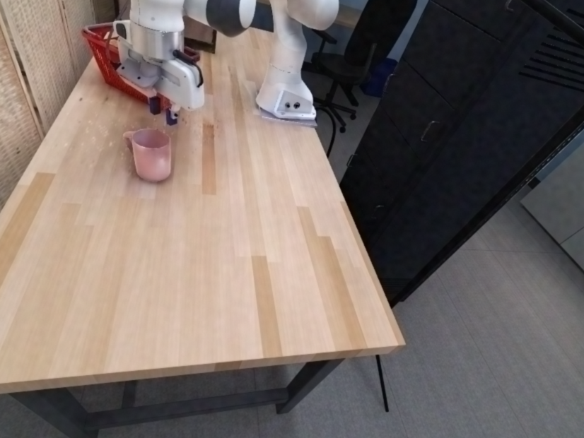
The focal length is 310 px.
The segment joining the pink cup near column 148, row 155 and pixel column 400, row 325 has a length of 1.436 meters.
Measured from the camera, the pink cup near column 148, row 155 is 0.675 meters away.
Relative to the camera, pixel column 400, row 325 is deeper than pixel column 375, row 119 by 0.401 meters.
